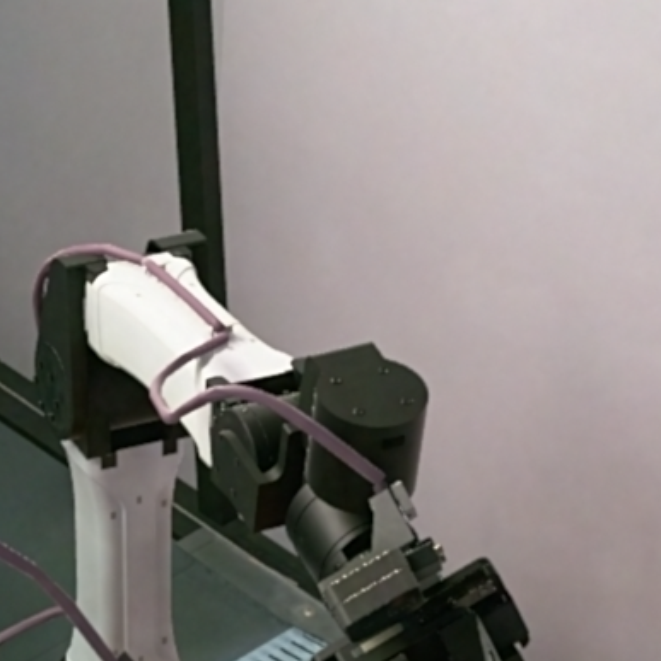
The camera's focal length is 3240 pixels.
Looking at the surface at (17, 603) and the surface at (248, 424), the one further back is the surface at (17, 603).
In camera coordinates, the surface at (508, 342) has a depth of 217 cm.
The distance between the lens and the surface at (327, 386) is 160 cm.
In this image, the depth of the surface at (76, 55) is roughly 239 cm.
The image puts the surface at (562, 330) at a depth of 212 cm.
